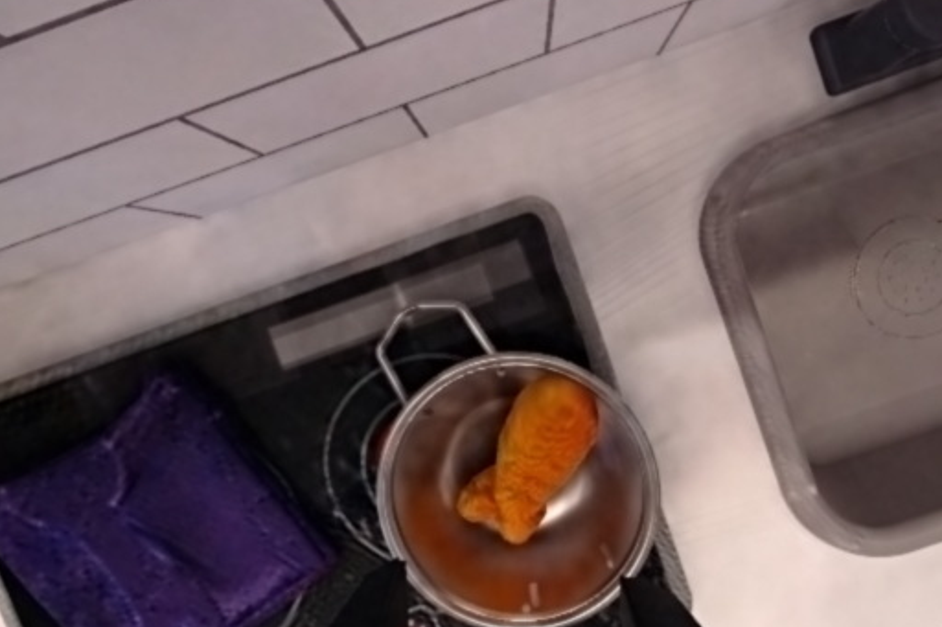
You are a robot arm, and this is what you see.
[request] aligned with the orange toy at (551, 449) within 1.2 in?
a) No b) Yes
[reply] b
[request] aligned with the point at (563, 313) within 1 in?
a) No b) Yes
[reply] a
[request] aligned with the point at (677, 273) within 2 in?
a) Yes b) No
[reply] b
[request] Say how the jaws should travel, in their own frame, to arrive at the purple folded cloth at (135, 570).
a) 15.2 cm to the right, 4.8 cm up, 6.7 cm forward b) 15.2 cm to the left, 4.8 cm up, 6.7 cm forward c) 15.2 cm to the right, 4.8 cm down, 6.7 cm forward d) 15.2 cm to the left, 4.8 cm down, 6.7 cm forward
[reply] d
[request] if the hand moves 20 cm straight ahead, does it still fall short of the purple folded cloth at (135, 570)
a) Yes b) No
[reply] b
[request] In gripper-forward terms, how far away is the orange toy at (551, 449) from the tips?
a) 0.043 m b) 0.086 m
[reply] a
